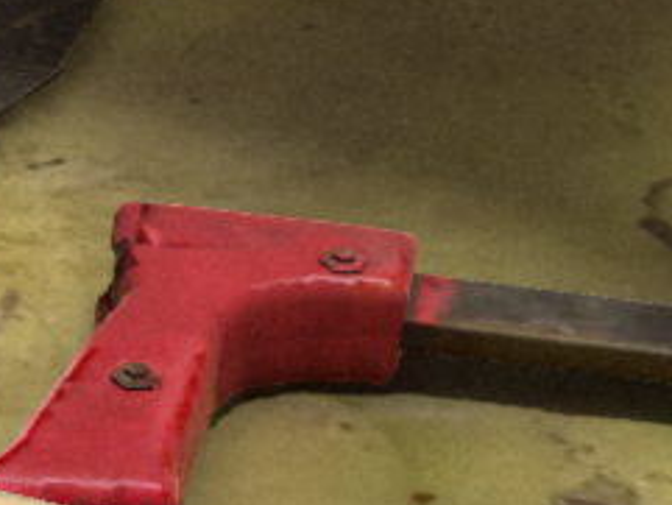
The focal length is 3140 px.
For this photo, is the point at (252, 48) or the hacksaw located at (93, 450) closer to the camera? Reply in plain English.

In this photo, of the point at (252, 48) and the hacksaw located at (93, 450), the one closer to the camera is the hacksaw located at (93, 450).

Find the distance between the point at (486, 202) and the camera. Reply in plain English.

The camera's distance to the point at (486, 202) comes out to 65.8 centimeters.

Which is nearer in depth, the point at (179, 154) or the point at (15, 425)? Reply in plain English.

Measured from the camera, the closer of the point at (179, 154) and the point at (15, 425) is the point at (15, 425).

how far away is the point at (338, 311) from the camera in this shot
Reply in plain English.

The distance from the camera to the point at (338, 311) is 57.7 centimeters.

What's the range from the camera to the point at (355, 196)? Reply in plain English.

The z-distance from the camera to the point at (355, 196) is 65.6 centimeters.

How far is the point at (59, 244) from me, looking through this camera? Reply in plain English.

The point at (59, 244) sits 63.0 centimeters from the camera.

Determine the distance from the hacksaw located at (93, 450) to the point at (338, 311). Reply in plain English.

Straight-line distance, the hacksaw located at (93, 450) to the point at (338, 311): 7.3 centimeters.

Distance from the point at (486, 202) to the point at (252, 48)? Reply in plain English.

A string stretched from the point at (252, 48) to the point at (486, 202) would measure 8.5 centimeters.

